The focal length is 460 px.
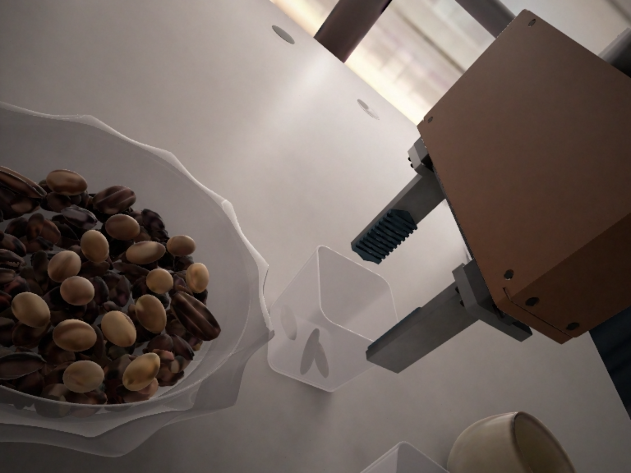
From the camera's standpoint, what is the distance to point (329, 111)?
688 millimetres

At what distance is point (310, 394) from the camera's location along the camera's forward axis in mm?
295

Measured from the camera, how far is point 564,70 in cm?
20.5

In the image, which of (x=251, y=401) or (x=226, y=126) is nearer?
(x=251, y=401)

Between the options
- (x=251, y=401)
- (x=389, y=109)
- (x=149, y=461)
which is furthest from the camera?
(x=389, y=109)

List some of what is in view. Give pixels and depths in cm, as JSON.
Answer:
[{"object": "dark brown elongated pod", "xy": [193, 318], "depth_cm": 23.4}, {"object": "plastic cup", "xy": [327, 332], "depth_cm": 25.7}, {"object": "beige nut", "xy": [181, 247], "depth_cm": 25.4}]

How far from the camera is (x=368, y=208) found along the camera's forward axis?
544 millimetres

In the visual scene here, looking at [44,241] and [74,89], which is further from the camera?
[74,89]

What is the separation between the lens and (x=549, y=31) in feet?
0.745

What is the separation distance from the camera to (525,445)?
34.2 centimetres

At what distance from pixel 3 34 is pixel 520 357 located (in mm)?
586

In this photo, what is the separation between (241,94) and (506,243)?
0.416m

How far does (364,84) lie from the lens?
0.935m

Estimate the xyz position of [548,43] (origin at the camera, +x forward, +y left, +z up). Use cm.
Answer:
(22.3, -11.4, 9.4)

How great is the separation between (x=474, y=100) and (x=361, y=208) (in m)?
0.281

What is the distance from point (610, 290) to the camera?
6.81 inches

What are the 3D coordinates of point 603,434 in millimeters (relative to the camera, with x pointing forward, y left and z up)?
(533, -336, -232)

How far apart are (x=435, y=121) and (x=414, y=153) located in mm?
23
